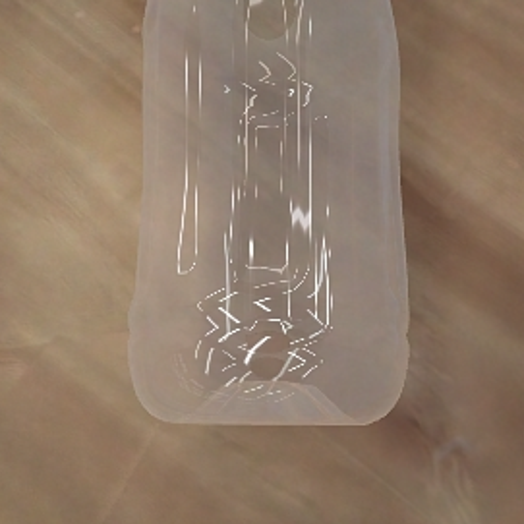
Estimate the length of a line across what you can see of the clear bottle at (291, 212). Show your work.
True size ≈ 5.5 cm
Endpoints: (141, 212), (402, 212)
Apparent size = 402 - 141 = 261 px
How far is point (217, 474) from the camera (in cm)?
15.5
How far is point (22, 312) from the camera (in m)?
0.166
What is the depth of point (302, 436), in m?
0.156
